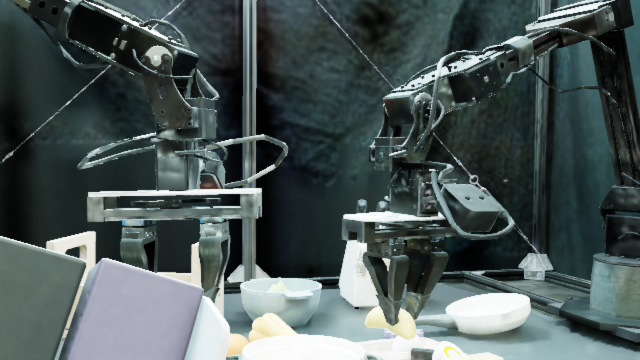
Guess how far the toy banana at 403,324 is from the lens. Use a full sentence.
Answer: The camera is separated from the toy banana at 403,324 by 752mm.
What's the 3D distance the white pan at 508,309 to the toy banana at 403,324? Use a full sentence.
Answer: Taking depth into account, the white pan at 508,309 and the toy banana at 403,324 are 335mm apart.
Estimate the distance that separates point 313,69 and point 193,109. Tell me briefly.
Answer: The straight-line distance between point 313,69 and point 193,109 is 722mm.
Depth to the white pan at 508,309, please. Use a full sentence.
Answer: From the lens, the white pan at 508,309 is about 1029mm away.
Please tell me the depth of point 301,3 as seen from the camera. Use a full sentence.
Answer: Seen from the camera, point 301,3 lies at a depth of 1297mm.
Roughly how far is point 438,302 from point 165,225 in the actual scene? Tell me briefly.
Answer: The real-world distance between point 438,302 and point 165,225 is approximately 485mm.
